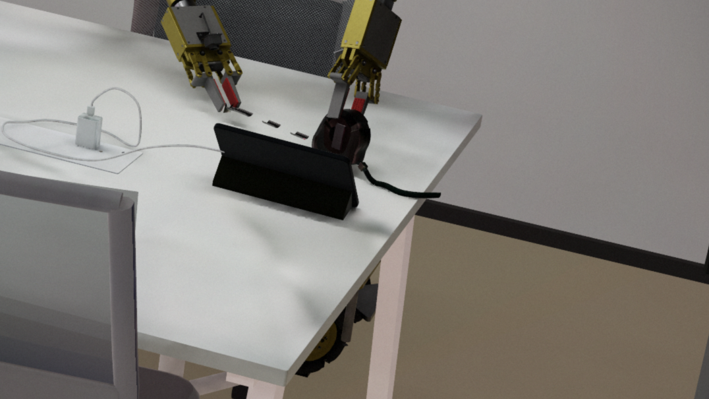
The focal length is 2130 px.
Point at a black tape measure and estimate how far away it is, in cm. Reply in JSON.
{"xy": [352, 142], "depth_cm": 352.2}
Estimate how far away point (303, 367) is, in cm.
446.6
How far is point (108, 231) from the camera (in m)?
2.698
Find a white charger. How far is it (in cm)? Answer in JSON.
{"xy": [86, 134], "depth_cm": 346.3}
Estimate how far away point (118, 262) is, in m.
2.711
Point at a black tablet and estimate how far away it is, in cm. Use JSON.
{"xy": [310, 191], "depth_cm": 338.1}
